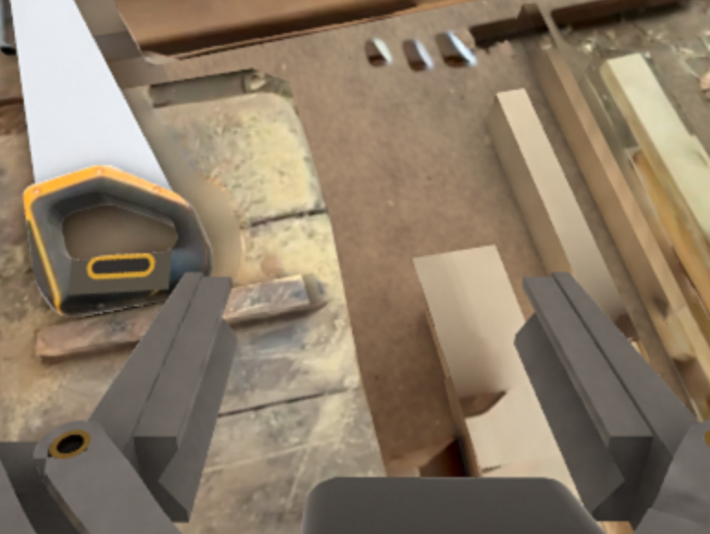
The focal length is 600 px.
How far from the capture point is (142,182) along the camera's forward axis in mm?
502

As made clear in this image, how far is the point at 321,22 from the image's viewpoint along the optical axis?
62.0 centimetres

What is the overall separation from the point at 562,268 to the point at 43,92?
3.851ft

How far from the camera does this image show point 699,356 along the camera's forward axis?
1.341 meters

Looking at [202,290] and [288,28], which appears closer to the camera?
[202,290]

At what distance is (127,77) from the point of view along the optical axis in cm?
91.5

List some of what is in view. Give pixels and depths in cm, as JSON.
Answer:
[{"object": "brown beam", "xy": [160, 17], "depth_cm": 59.3}, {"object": "saw", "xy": [68, 156], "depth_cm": 52.7}]

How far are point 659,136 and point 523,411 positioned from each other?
0.754m

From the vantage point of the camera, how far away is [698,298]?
54.63 inches

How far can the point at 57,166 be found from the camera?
523 millimetres

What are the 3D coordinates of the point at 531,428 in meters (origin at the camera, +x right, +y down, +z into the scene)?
(0.307, 0.275, 1.080)

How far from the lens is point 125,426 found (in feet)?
0.348

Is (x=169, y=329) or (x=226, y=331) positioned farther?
(x=226, y=331)

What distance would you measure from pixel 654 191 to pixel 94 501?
1.543 meters

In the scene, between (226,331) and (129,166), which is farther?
(129,166)

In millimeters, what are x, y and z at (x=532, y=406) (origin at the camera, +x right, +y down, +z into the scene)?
(314, 240, 1092)

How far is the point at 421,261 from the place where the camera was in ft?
3.855

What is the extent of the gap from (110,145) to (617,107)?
130.6cm
